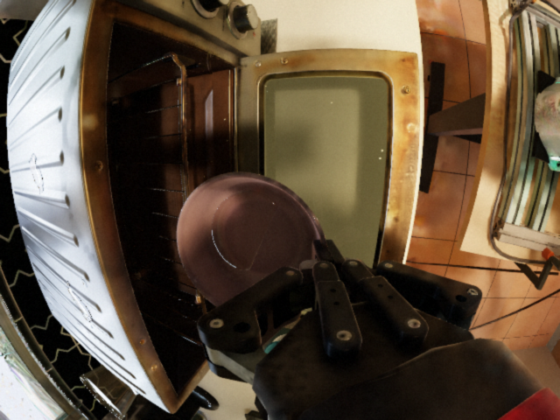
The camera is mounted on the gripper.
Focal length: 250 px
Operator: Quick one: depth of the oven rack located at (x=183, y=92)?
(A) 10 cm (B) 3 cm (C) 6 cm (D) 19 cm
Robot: D
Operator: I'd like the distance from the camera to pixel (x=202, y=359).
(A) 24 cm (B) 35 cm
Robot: A
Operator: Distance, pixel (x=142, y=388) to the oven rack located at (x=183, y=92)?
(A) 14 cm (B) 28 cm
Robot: B
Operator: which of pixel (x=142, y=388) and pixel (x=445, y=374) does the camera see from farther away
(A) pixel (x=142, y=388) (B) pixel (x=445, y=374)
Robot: A
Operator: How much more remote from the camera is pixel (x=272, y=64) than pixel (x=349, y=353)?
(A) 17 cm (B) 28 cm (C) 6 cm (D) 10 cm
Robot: A
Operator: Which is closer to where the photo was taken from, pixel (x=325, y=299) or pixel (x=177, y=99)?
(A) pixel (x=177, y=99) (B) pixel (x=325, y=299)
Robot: B
